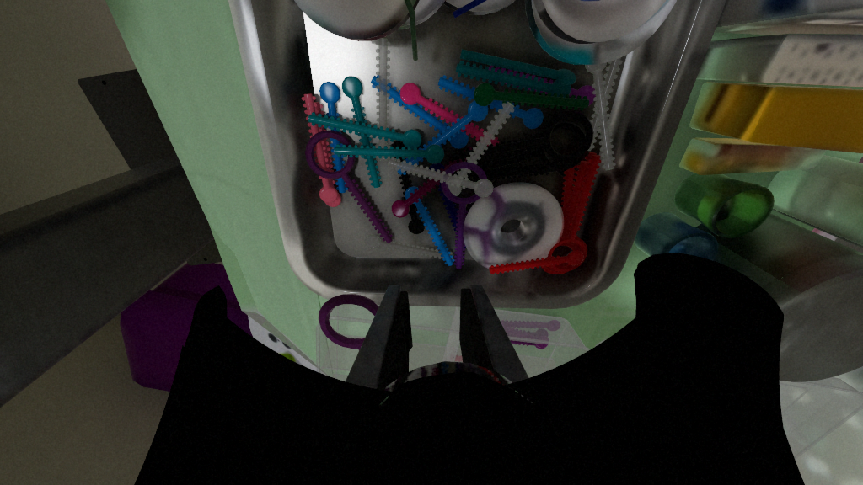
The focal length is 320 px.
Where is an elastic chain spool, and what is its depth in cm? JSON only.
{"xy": [547, 233], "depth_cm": 20.0}
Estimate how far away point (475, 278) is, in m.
0.220
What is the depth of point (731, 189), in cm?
16.9
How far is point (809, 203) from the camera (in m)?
0.176
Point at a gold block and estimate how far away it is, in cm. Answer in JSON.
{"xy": [774, 117], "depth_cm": 14.2}
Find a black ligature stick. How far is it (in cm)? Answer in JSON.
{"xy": [509, 161], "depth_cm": 18.4}
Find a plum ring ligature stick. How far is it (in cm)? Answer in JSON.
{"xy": [309, 148], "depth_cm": 17.5}
